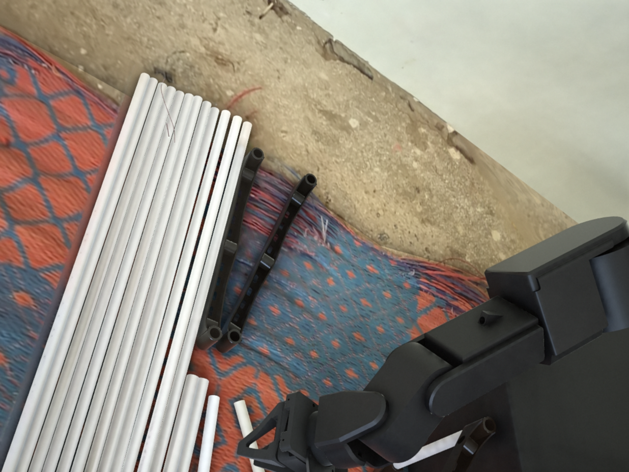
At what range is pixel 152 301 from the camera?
1.159 meters

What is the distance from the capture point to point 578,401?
1.131 metres

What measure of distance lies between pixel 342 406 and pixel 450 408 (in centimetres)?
10.7

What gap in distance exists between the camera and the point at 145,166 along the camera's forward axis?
123.7 centimetres

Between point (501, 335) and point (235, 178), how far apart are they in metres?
0.491

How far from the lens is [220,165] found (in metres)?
1.308

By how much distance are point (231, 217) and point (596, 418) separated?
52.5 centimetres

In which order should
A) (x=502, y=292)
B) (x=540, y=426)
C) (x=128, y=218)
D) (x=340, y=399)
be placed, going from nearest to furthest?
1. (x=340, y=399)
2. (x=502, y=292)
3. (x=540, y=426)
4. (x=128, y=218)

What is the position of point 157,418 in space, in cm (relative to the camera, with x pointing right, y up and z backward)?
(-18.1, -21.0, -109.9)

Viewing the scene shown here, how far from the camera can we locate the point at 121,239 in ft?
3.852

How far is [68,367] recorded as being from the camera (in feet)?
3.514

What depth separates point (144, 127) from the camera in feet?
4.156

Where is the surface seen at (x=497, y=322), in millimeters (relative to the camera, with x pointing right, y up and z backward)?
(187, -89, -973)

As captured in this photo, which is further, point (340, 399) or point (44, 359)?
point (44, 359)

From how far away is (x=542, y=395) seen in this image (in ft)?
3.630

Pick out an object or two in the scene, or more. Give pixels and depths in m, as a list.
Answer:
- black crossbar (245,179): 1.311 m
- short white rod (208,427): 1.127 m
- long white rod (14,449): 1.003 m

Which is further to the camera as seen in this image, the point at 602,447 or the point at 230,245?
the point at 230,245

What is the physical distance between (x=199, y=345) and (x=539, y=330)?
1.396 feet
